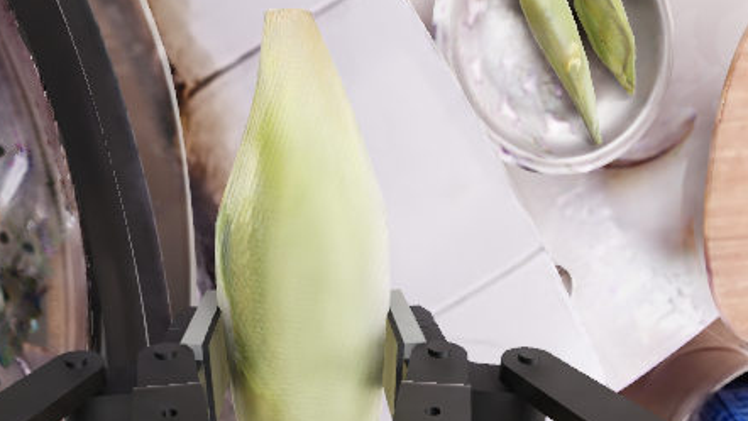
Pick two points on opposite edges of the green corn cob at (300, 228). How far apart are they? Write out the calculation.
True size ≈ 4.1 cm
Opposite edges: (215, 228), (388, 228)
Apparent size = 388 − 215 = 173 px
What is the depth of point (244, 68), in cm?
23.0
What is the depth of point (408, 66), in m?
0.231
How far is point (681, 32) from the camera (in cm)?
55.6
